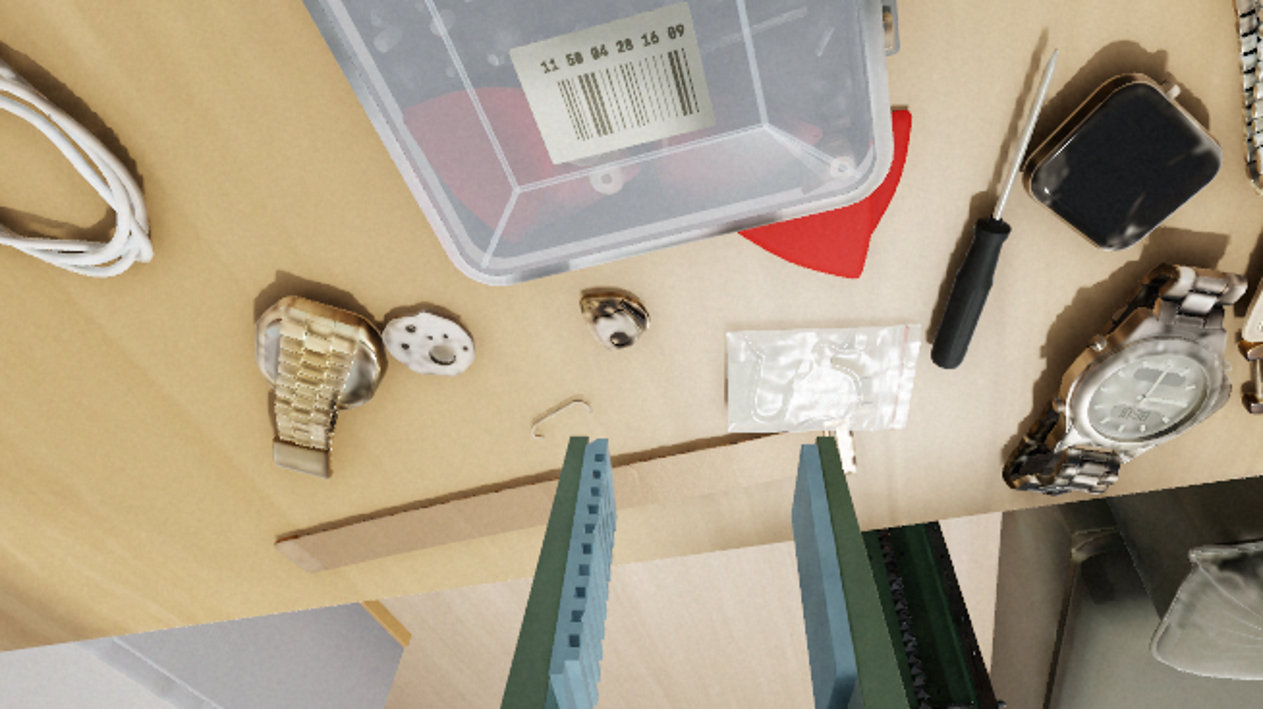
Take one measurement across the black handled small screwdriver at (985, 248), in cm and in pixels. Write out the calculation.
Physical size ≈ 8.8 cm
Edges: (941, 368), (1058, 56)
Apparent size = √((1058 - 941)² + (368 - 56)²) = 333 px
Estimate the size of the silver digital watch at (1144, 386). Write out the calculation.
Physical size ≈ 8.8 cm
Edges: (1056, 496), (1237, 274)
Apparent size = √((1237 - 1056)² + (496 - 274)²) = 286 px
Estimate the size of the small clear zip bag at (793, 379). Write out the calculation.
Physical size ≈ 5.9 cm
Edges: (728, 381), (913, 377)
Apparent size = √((913 - 728)² + (381 - 377)²) = 185 px
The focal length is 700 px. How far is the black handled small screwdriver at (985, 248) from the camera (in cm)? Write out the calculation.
Distance from the camera = focal length × physical size / apparent size = 700 × 8.8 / 333 = 18.5 cm
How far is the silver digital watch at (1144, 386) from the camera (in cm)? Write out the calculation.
Distance from the camera = focal length × physical size / apparent size = 700 × 8.8 / 286 = 21.5 cm
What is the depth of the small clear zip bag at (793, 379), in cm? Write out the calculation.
Distance from the camera = focal length × physical size / apparent size = 700 × 5.9 / 185 = 22.3 cm
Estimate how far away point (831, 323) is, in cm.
21.6
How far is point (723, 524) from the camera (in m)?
0.281
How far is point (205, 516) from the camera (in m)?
0.278
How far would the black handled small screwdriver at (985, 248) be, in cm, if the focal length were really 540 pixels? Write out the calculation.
Distance from the camera = focal length × physical size / apparent size = 540 × 8.8 / 333 = 14.3 cm
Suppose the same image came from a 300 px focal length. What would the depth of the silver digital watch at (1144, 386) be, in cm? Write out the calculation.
Distance from the camera = focal length × physical size / apparent size = 300 × 8.8 / 286 = 9.2 cm
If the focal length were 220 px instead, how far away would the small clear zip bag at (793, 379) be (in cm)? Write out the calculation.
Distance from the camera = focal length × physical size / apparent size = 220 × 5.9 / 185 = 7.0 cm
